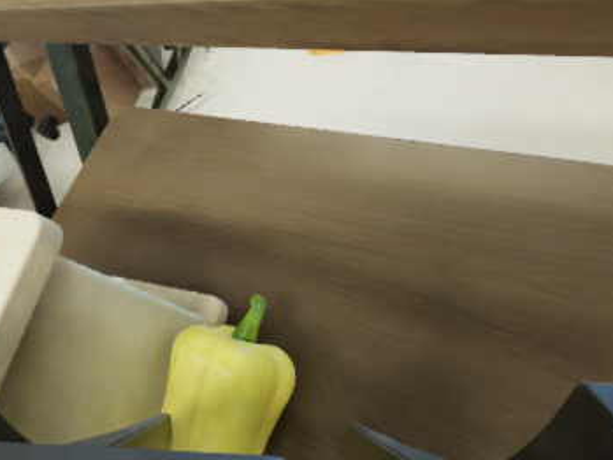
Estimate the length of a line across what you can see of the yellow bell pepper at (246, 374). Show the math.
Physical size ≈ 4.8 cm
Endpoints: (168, 370), (294, 377)
Size in the image = √((294 - 168)² + (377 - 370)²) = 126 px
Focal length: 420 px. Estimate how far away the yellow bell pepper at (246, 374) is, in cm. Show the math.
Depth = focal length × physical size / size in the image = 420 × 4.8 / 126 = 16.0 cm
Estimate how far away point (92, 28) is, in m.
0.130
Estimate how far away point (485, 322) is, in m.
0.162
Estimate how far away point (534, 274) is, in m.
0.163
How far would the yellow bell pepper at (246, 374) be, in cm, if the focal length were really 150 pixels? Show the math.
Depth = focal length × physical size / size in the image = 150 × 4.8 / 126 = 5.7 cm
